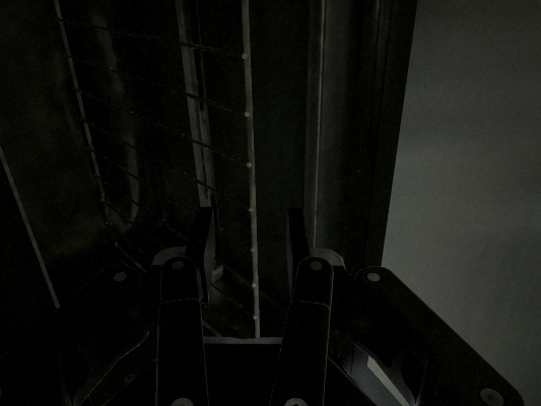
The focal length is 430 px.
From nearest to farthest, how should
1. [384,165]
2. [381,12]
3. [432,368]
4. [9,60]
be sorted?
[432,368]
[381,12]
[384,165]
[9,60]

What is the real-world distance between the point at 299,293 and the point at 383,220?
9.9cm

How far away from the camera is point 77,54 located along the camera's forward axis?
0.332 meters

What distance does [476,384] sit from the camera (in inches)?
4.14

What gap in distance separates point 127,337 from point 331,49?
146mm

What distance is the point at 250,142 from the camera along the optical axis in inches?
7.41

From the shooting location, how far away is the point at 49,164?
1.138 feet

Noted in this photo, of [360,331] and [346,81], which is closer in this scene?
[360,331]

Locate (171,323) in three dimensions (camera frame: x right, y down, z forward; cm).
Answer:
(-2.7, 3.3, 11.5)

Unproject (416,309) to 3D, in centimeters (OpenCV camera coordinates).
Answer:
(4.3, 3.2, 12.7)

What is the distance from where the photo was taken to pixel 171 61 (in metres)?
0.320

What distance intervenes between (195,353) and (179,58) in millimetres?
255

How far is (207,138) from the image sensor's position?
0.953 feet

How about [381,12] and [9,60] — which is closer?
[381,12]

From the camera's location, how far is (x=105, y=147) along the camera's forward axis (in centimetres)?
37.5

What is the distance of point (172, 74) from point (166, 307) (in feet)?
0.810

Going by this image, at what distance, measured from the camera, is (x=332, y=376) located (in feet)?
0.359

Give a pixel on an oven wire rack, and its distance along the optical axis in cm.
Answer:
(250, 123), 18.4 cm
